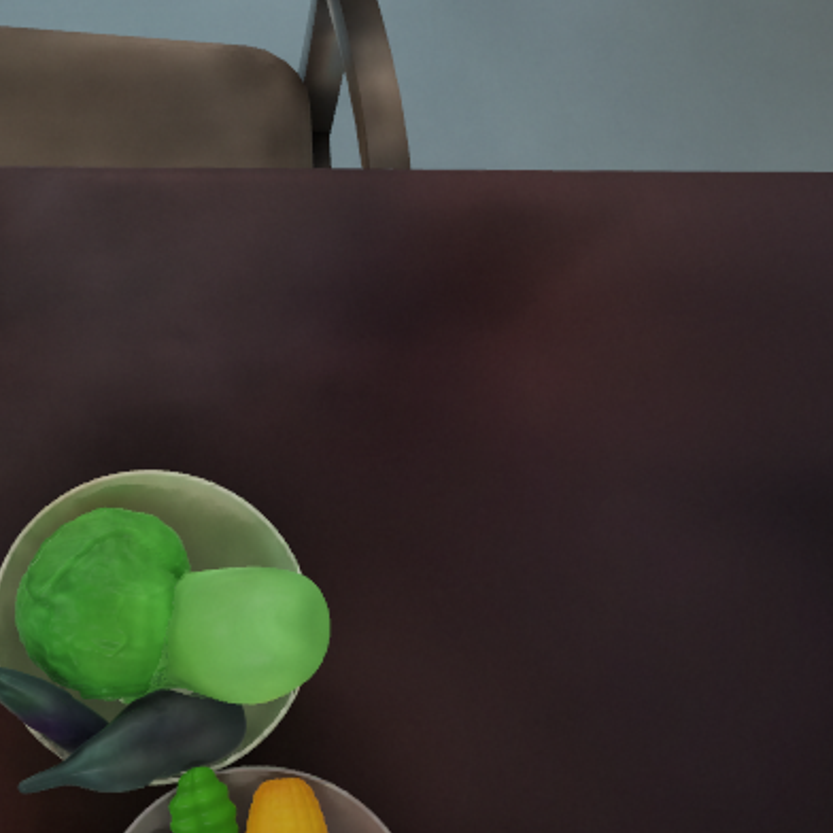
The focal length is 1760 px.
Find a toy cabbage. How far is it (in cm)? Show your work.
Pixel: (86, 613)
Endpoints: (75, 690), (122, 508)
Size in pixels = sqrt((122 - 75)^2 + (690 - 508)^2) = 188 px
True size: about 9.8 cm
Distance = focal length * true size / size in pixels = 1760 * 9.8 / 188 = 91.7 cm
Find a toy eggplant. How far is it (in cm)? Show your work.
Pixel: (166, 721)
Endpoints: (119, 714), (144, 785)
Size in pixels = sqrt((144 - 119)^2 + (785 - 714)^2) = 75 px
True size: about 3.8 cm
Distance = focal length * true size / size in pixels = 1760 * 3.8 / 75 = 89.2 cm
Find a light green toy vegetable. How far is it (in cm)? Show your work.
Pixel: (273, 615)
Endpoints: (165, 629), (329, 641)
Size in pixels = sqrt((329 - 165)^2 + (641 - 629)^2) = 164 px
True size: about 8.3 cm
Distance = focal length * true size / size in pixels = 1760 * 8.3 / 164 = 89.1 cm
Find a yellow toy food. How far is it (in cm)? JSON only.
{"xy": [287, 821], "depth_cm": 88.5}
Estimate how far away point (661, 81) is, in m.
2.044
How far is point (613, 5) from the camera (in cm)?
207.0
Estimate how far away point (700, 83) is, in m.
2.049
